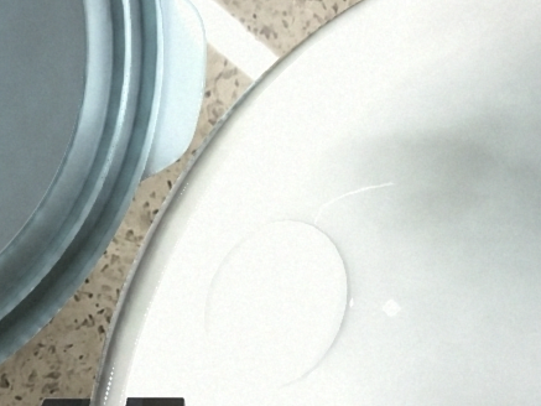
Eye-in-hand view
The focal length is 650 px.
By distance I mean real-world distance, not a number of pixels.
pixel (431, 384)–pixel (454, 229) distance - 3.7 centimetres
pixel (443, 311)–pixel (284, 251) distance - 4.2 centimetres
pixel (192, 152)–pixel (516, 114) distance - 16.8 centimetres
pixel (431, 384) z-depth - 15.6 centimetres
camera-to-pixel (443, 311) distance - 15.7 centimetres
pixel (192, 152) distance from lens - 27.4 centimetres
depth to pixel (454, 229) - 15.0 centimetres
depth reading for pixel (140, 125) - 16.5 centimetres
